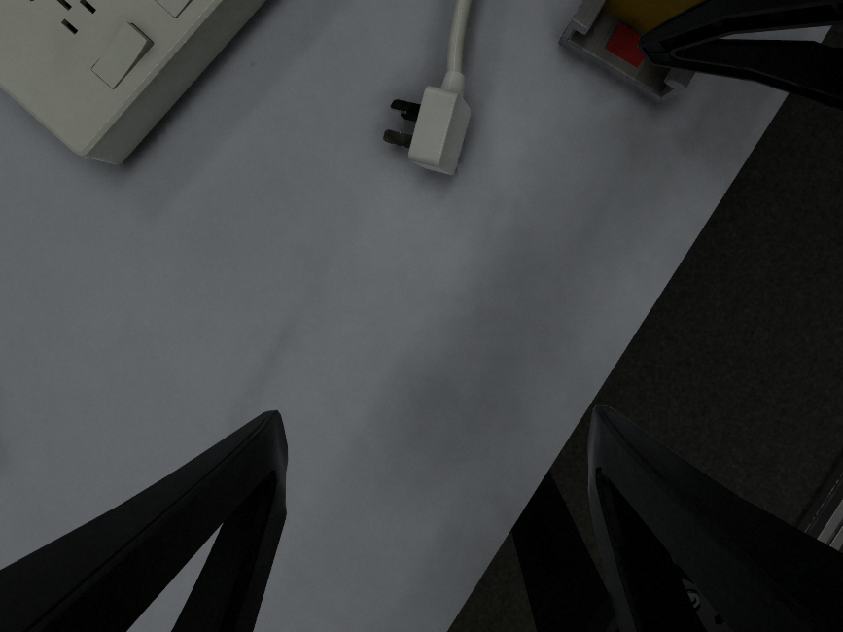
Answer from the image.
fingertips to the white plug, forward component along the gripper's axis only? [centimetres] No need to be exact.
13 cm
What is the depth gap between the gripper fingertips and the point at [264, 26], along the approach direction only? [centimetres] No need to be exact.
19 cm
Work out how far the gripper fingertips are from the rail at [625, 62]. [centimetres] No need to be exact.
21 cm
